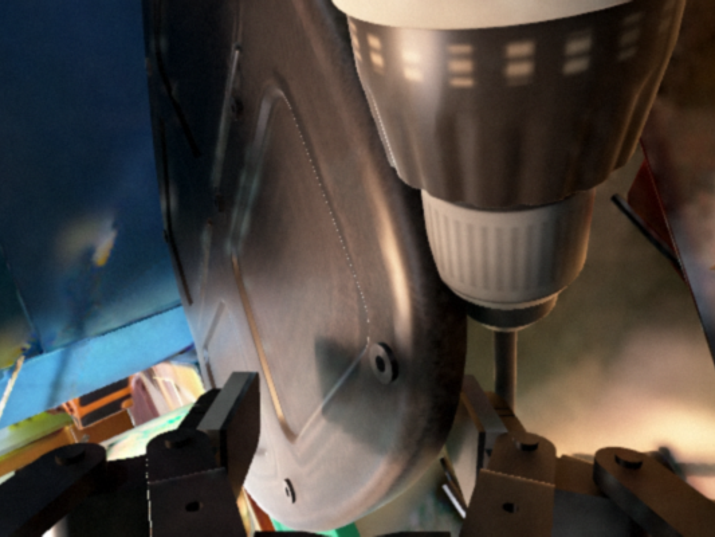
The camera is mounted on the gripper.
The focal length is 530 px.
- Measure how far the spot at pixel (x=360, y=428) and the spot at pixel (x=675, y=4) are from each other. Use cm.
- About 11.1 centimeters.
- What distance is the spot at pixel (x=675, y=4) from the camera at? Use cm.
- About 6.2 centimeters.
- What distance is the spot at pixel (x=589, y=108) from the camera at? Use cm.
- About 6.6 centimeters.
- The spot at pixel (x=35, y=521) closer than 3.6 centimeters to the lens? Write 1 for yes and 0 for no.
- 0
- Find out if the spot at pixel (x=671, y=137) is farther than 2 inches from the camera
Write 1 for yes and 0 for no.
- 1
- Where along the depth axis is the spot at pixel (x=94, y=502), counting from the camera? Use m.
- About 0.098 meters.
